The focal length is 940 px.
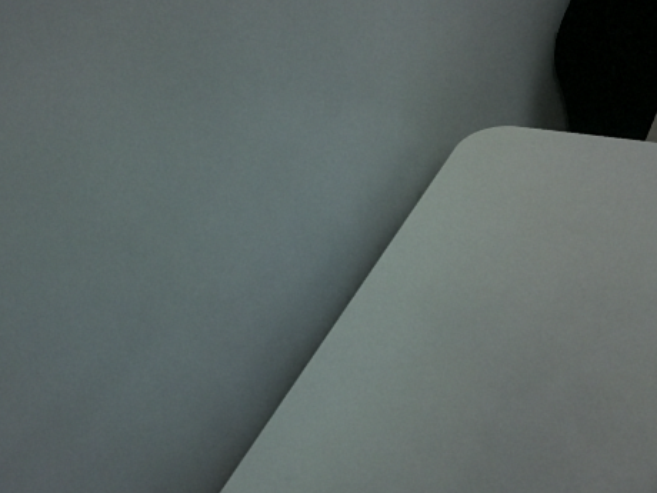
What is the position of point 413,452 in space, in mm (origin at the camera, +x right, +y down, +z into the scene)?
(40, 97, 446)

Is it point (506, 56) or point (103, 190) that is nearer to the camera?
point (103, 190)

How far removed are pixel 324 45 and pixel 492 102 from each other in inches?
10.11

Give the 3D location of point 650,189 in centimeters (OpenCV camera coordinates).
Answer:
(18.5, -3.3, 55.7)

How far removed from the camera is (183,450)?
444 millimetres

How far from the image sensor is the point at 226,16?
412mm

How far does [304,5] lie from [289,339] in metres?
0.18

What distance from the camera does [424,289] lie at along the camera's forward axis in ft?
1.74

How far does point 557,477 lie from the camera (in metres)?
0.42

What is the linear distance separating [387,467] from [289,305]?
108 mm

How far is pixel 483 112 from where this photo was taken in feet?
2.31

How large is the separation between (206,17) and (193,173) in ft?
0.22

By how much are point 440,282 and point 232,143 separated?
160 millimetres

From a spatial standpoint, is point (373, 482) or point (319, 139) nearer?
point (373, 482)

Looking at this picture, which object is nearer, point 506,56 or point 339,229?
point 339,229

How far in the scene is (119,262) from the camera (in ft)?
1.24

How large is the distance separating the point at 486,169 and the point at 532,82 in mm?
214

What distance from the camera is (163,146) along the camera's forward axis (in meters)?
0.39

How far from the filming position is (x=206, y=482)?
46.6cm

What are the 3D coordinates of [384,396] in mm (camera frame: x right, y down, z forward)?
(28, 75, 475)

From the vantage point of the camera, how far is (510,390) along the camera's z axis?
1.521 feet

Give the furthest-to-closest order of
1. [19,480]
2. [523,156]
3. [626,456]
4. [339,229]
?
[523,156] → [339,229] → [626,456] → [19,480]

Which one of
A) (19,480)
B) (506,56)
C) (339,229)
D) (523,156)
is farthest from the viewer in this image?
(506,56)
